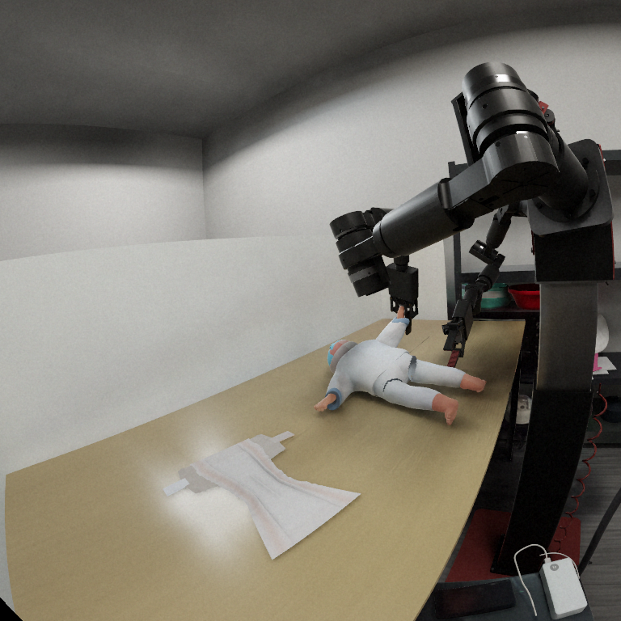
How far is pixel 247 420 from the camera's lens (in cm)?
79.8

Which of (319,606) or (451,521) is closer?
(319,606)

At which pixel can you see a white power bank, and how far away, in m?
(562, 571), 0.356 m

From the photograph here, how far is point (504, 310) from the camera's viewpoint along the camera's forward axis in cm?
142.6

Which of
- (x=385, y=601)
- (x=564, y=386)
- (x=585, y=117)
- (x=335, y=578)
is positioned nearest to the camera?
(x=385, y=601)

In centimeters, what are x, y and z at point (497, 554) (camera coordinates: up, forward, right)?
(-90.2, 77.5, 63.0)

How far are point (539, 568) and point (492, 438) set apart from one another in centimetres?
75.1

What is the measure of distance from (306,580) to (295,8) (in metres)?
2.43

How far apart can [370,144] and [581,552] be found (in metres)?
2.63

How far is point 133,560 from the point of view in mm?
332

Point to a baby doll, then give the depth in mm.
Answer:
(378, 360), 847 mm

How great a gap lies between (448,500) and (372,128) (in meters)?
2.30

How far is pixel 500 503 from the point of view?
3.483 feet

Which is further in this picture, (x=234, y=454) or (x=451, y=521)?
(x=234, y=454)

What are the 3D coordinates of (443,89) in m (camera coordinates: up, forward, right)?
(1.470, 1.630, 0.846)

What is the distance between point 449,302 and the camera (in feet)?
6.41

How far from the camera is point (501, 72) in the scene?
0.827 feet

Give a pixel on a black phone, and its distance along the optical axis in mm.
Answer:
[503,594], 386 mm

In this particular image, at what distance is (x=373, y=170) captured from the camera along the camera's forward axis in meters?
2.10

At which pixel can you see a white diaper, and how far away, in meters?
(238, 471), 0.573 meters

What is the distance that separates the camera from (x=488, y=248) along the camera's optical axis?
1.16 meters
